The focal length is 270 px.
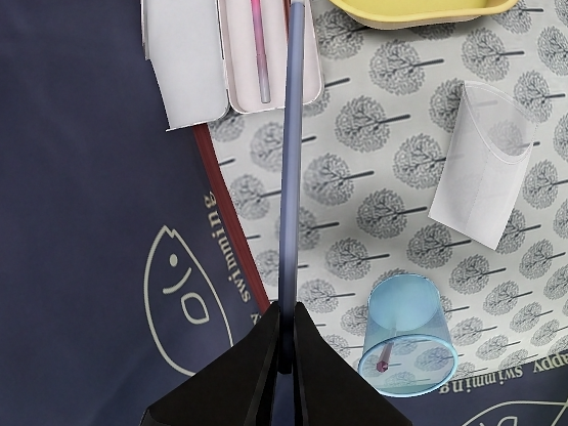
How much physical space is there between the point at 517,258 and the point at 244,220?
1.025 ft

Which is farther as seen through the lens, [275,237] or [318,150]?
[275,237]

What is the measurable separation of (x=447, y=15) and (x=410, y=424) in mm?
212

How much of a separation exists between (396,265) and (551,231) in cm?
18.8

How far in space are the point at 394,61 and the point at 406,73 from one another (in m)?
0.01

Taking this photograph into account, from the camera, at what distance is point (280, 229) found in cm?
10.2

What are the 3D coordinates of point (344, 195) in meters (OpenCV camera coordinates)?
(0.058, -0.017, 0.260)

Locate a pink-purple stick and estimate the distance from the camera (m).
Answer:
[257, 8], 0.209 m

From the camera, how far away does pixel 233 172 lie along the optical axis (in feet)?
0.94

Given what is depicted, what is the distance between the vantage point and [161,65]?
0.25 meters

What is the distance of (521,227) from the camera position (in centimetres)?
20.8

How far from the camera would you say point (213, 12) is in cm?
22.2

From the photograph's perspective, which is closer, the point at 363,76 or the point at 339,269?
the point at 363,76

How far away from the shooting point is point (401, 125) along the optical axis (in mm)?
221

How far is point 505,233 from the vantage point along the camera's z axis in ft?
0.71

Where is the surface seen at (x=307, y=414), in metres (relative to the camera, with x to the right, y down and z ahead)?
(0.004, 0.038, 0.042)

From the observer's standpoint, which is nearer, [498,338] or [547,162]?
[547,162]

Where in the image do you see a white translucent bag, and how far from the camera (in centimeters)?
(488, 126), 19.0 centimeters

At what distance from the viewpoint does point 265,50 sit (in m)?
0.23

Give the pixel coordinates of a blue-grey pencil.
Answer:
(287, 342)
